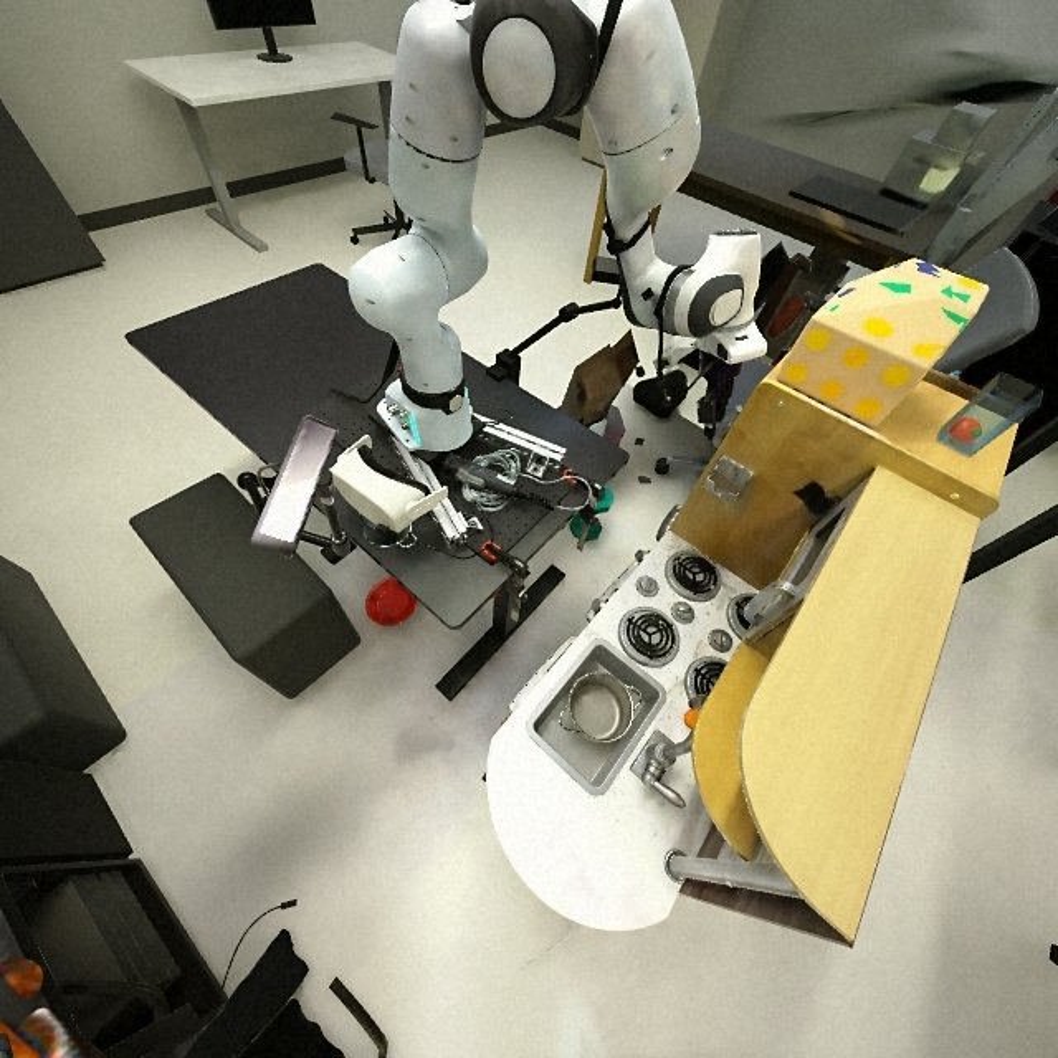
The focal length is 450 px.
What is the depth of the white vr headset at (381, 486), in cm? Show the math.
Real span ≈ 18.6 cm
Opposite edges: (338, 458), (423, 514)
Span in the image = √((423 − 338)² + (514 − 458)²) = 102 px
Distance = focal length × real span / span in the image = 450 × 18.6 / 102 = 82.1 cm
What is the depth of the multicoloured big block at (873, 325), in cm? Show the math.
Real span ≈ 19.4 cm
Opposite edges: (834, 294), (928, 369)
Span in the image = √((928 − 834)² + (369 − 294)²) = 120 px
Distance = focal length × real span / span in the image = 450 × 19.4 / 120 = 72.8 cm
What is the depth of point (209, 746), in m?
1.27
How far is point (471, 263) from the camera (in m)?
0.70
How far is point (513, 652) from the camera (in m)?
1.50
